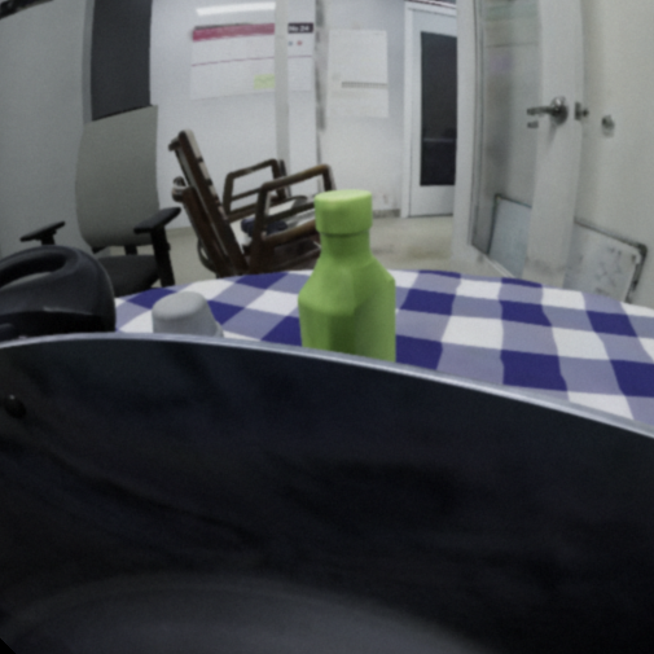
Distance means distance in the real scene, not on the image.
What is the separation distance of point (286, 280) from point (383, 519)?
0.301m

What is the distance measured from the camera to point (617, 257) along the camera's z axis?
0.928 meters

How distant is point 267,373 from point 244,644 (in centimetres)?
10.7

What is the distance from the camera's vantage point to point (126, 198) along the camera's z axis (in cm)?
116.6

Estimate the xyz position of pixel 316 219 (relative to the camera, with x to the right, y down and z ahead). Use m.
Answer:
(-0.004, -0.041, 0.130)

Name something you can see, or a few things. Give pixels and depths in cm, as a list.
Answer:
- office chair (126, 134): 107.3 cm
- green oil bottle (339, 306): 13.0 cm
- wooden chair (189, 200): 88.9 cm

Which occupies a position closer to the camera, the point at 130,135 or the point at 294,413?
the point at 294,413

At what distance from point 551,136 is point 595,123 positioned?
0.283 metres

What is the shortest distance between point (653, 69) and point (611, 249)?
0.668m

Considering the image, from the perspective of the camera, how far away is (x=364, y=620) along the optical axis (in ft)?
0.310

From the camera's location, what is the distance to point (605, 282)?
0.998m

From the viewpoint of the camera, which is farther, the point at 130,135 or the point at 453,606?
the point at 130,135

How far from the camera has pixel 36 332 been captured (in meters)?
0.082

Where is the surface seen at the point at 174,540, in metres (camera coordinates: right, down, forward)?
(-0.057, 0.080, 0.107)

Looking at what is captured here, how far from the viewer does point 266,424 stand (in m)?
0.072

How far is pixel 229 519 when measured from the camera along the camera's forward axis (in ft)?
0.321

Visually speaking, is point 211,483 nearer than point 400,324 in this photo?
Yes

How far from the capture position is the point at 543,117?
0.868 m
